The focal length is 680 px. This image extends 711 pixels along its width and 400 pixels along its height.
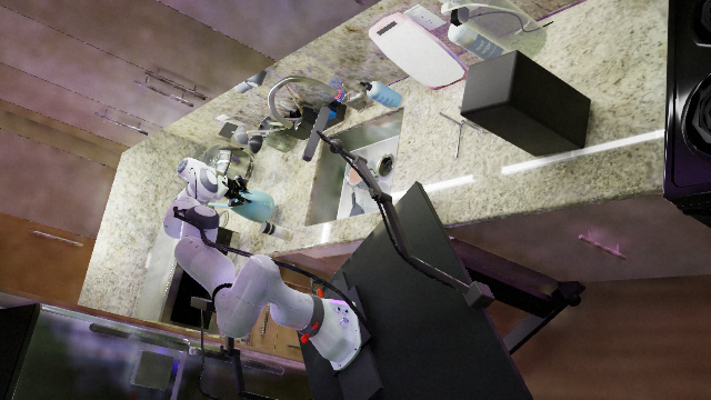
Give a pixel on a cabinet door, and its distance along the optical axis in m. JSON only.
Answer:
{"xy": [234, 62], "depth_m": 1.966}

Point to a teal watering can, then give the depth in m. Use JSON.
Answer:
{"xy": [262, 203], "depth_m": 2.813}

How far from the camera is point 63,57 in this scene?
2121 mm

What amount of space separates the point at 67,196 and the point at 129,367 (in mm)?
840

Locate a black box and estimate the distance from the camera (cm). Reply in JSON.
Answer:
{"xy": [517, 109], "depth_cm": 157.3}

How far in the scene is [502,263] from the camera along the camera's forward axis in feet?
8.054

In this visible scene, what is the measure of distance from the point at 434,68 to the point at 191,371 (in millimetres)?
1357

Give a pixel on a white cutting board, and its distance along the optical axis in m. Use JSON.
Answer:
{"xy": [409, 39], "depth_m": 2.141}

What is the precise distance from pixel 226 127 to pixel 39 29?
3.720 ft

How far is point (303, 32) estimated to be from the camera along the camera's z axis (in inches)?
68.80

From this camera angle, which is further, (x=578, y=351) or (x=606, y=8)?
(x=578, y=351)

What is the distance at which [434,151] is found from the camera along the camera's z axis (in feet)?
7.179

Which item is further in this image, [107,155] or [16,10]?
[107,155]

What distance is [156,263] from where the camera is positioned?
10.141ft

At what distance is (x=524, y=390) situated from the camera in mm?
1546

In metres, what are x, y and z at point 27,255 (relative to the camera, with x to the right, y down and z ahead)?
(-1.269, 0.213, 2.631)

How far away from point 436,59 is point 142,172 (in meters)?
1.707

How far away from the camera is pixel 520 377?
1.580 m

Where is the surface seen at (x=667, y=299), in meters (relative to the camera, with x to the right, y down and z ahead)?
(1.065, 0.340, 2.326)

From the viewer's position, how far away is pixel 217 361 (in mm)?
2500

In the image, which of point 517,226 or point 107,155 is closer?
point 517,226
